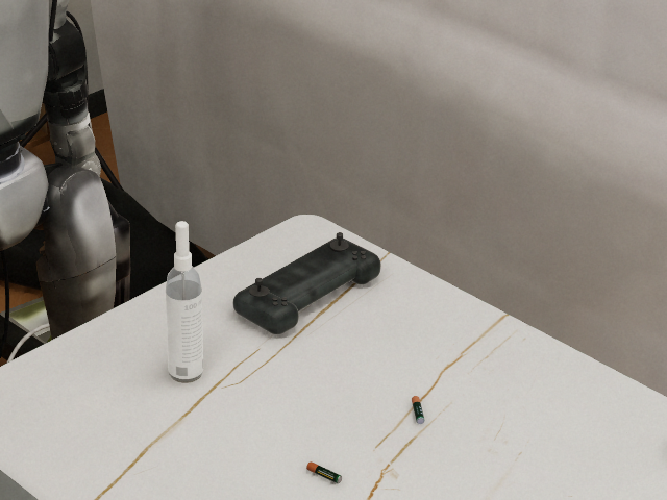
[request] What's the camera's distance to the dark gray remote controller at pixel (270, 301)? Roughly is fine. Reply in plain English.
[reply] Measured from the camera, the dark gray remote controller at pixel (270, 301) is 7 feet away.
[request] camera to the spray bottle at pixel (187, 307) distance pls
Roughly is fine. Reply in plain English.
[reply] From the lens, the spray bottle at pixel (187, 307) is about 7 feet away.
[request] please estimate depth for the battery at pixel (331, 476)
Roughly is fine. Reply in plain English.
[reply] Along the camera's viewing axis, the battery at pixel (331, 476) is 6 feet out.
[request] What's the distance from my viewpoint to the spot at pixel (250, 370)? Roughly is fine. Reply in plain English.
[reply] From the lens, the spot at pixel (250, 370) is about 7 feet away.
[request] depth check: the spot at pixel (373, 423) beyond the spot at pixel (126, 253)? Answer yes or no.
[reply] no
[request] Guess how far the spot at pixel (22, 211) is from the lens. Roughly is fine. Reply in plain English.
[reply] In this image, the depth of the spot at pixel (22, 211) is roughly 7 feet.
